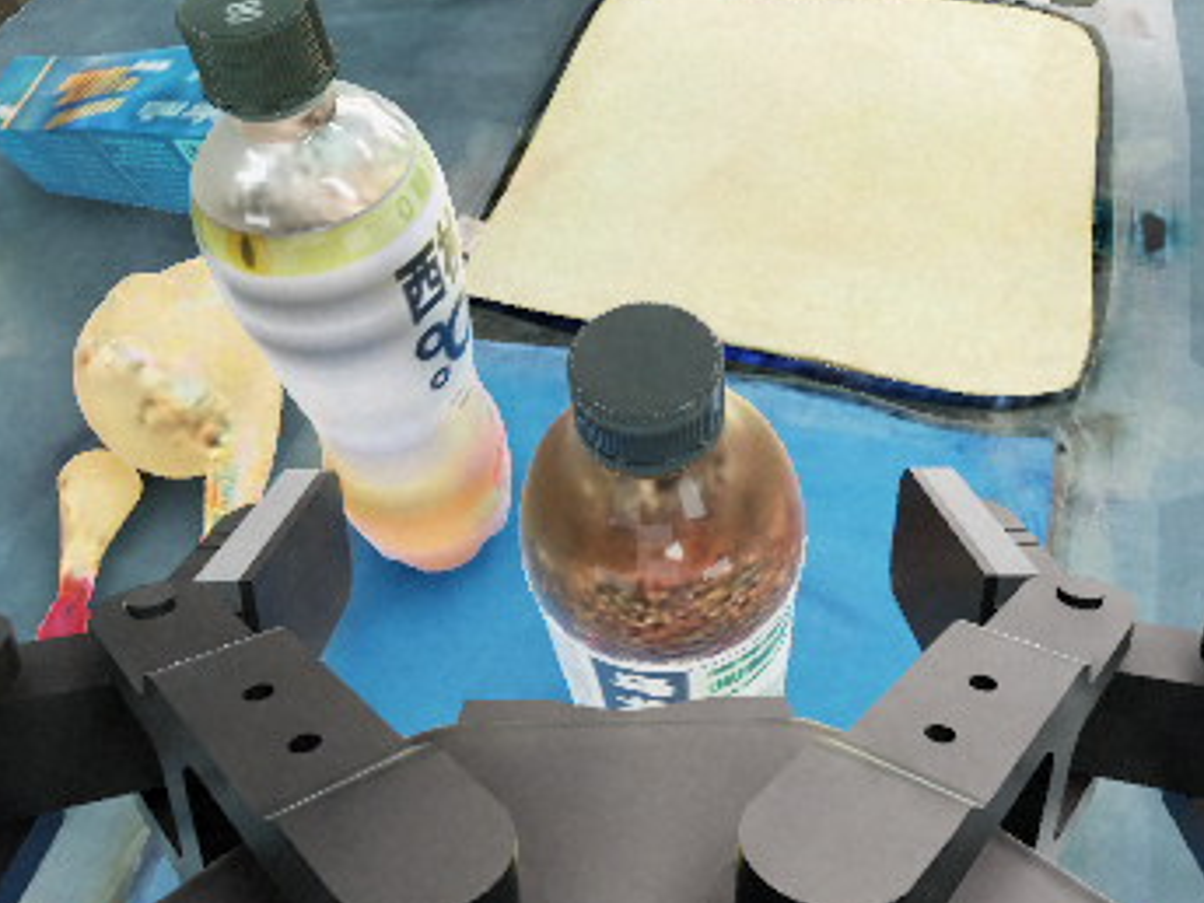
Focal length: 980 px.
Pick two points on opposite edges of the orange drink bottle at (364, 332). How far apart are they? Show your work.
Physical size ≈ 5.9 cm
Edges: (266, 361), (468, 303)
Apparent size = √((468 - 266)² + (361 - 303)²) = 210 px
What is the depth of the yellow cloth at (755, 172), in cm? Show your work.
Physical size ≈ 29.5 cm
Edges: (518, 138), (1112, 223)
Apparent size = √((1112 - 518)² + (223 - 138)²) = 600 px
Distance = focal length × physical size / apparent size = 980 × 29.5 / 600 = 48.2 cm
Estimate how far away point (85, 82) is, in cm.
45.6
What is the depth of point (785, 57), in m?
0.54
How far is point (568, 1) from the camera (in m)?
0.58
